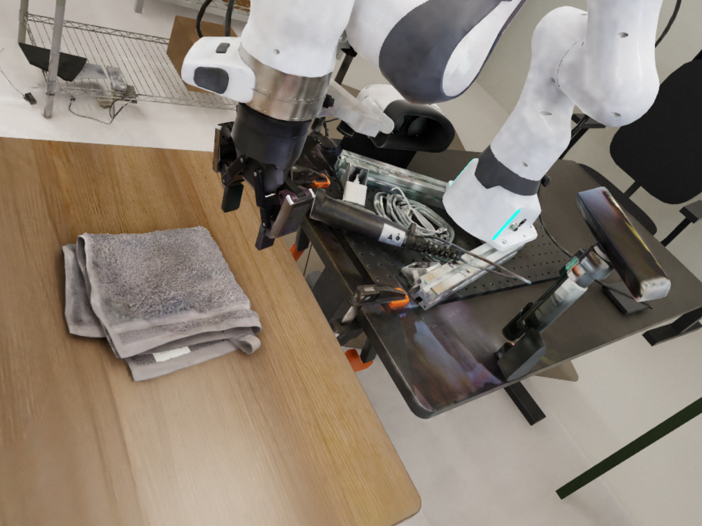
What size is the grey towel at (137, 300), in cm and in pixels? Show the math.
Real span ≈ 19.5 cm
Opposite edges: (65, 318), (234, 276)
Span in the image = √((234 − 65)² + (318 − 276)²) = 174 px
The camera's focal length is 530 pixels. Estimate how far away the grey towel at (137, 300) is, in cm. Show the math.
Depth = focal length × real span / span in the image = 530 × 19.5 / 174 = 59.4 cm
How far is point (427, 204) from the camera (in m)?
1.07
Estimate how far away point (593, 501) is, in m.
1.72
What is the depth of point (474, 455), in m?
1.63
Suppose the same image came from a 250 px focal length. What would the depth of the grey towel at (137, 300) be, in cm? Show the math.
Depth = focal length × real span / span in the image = 250 × 19.5 / 174 = 28.0 cm
